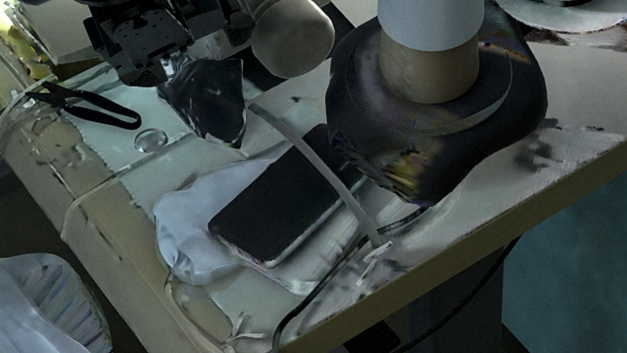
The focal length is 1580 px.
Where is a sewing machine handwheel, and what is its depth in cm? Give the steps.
Position in the image: (277, 39)
Edge pixels: (259, 5), (319, 64)
Size in the image = √((319 − 259)² + (64 − 5)²) = 84 px
True size ≈ 6.6 cm
Distance from the camera = focal length × true size / size in the image = 1580 × 6.6 / 84 = 124.1 cm
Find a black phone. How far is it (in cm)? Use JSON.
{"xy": [303, 198], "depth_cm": 118.9}
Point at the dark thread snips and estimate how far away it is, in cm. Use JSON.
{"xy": [93, 115], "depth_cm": 125.6}
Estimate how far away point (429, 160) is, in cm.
106.0
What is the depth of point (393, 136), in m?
1.064
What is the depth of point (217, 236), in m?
1.172
